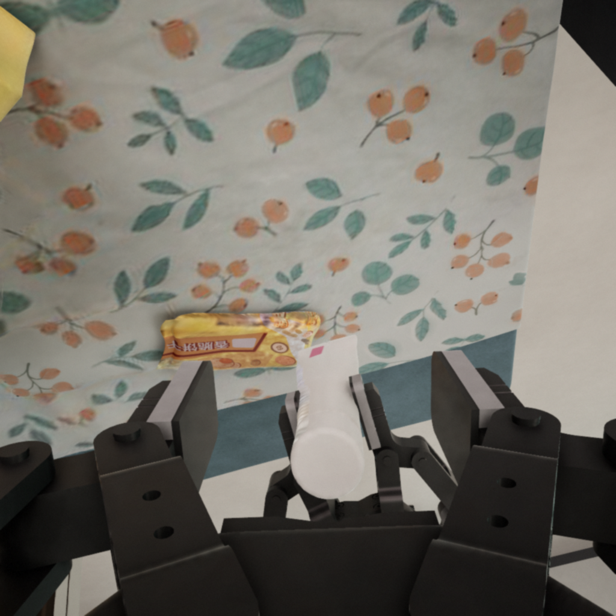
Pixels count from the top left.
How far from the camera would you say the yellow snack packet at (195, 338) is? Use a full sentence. The yellow snack packet at (195, 338) appears at a camera distance of 591 millimeters.
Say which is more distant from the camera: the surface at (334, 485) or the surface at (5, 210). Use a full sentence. Between the surface at (334, 485) and the surface at (5, 210), the more distant from the lens is the surface at (5, 210).
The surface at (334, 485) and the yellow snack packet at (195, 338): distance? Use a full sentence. The vector from the surface at (334, 485) to the yellow snack packet at (195, 338) has a length of 362 millimeters.
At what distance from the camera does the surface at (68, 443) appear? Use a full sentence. The z-distance from the camera to the surface at (68, 443) is 744 millimeters.
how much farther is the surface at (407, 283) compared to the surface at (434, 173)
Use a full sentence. The camera's distance to the surface at (407, 283) is greater than its distance to the surface at (434, 173) by 110 millimeters.
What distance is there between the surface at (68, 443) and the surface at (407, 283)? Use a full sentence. The surface at (68, 443) and the surface at (407, 283) are 468 millimeters apart.
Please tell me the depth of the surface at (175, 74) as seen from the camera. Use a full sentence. In camera coordinates, the surface at (175, 74) has a depth of 391 millimeters.
